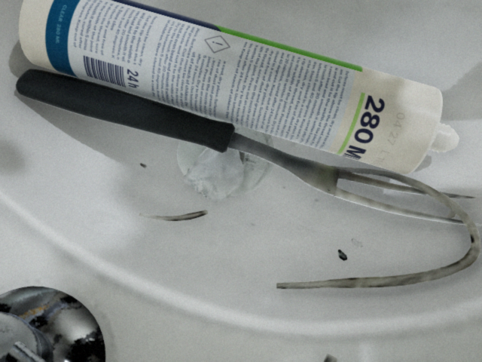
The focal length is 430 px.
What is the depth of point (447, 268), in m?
0.191
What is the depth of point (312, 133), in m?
0.216
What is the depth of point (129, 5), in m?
0.218
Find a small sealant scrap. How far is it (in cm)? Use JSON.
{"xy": [196, 214], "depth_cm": 24.5}
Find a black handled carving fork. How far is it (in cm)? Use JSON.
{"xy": [62, 97], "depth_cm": 22.6}
